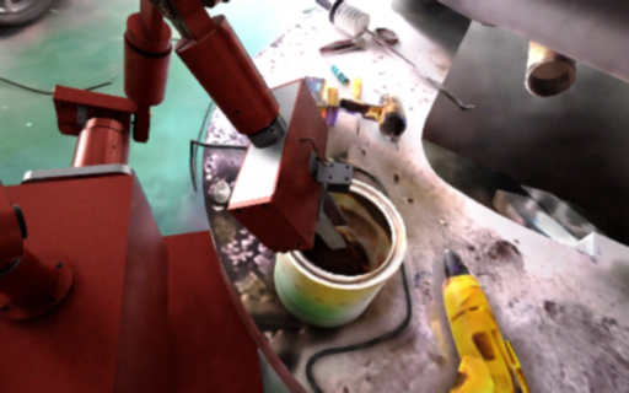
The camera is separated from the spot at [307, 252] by 0.542m.
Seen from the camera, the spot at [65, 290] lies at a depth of 0.342m.
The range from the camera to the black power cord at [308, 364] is 0.437m.
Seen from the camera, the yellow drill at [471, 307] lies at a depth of 0.463m.
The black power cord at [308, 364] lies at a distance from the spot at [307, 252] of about 0.170m.
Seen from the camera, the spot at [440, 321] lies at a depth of 0.508m.
